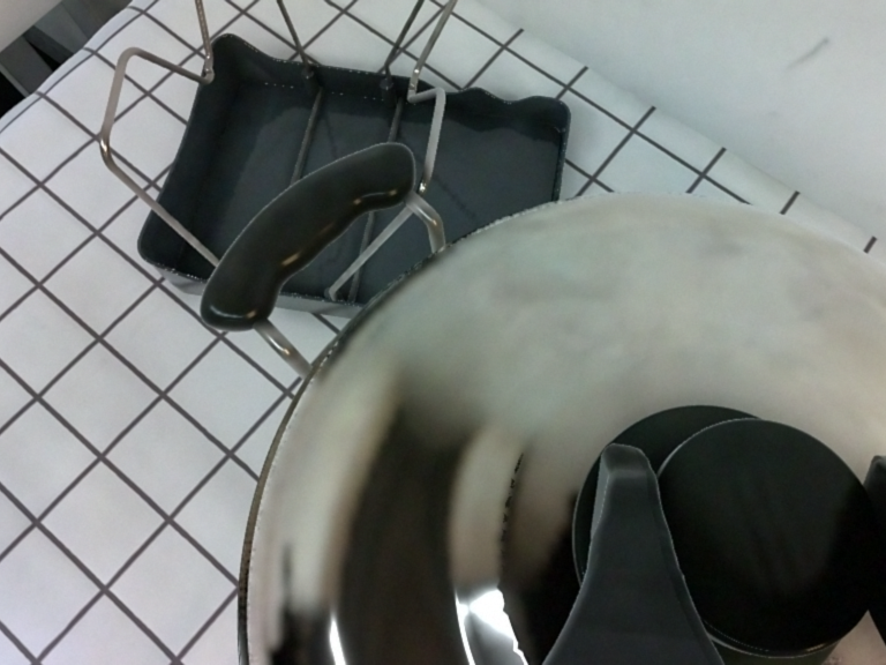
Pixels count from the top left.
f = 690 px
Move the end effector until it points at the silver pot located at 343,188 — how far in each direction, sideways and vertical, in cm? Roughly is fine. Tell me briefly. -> 9 cm left and 3 cm up, roughly.
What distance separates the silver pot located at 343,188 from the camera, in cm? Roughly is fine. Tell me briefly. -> Depth: 21 cm.
